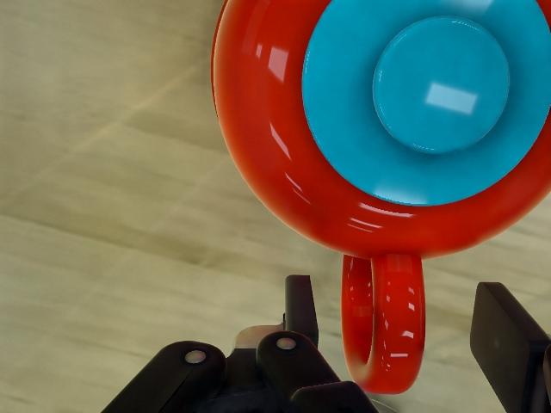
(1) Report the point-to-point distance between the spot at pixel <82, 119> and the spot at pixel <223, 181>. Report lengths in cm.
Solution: 5.8 cm.
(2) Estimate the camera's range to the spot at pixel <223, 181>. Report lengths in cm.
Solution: 22.9 cm.
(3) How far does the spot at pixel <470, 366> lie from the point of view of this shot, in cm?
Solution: 24.9 cm.
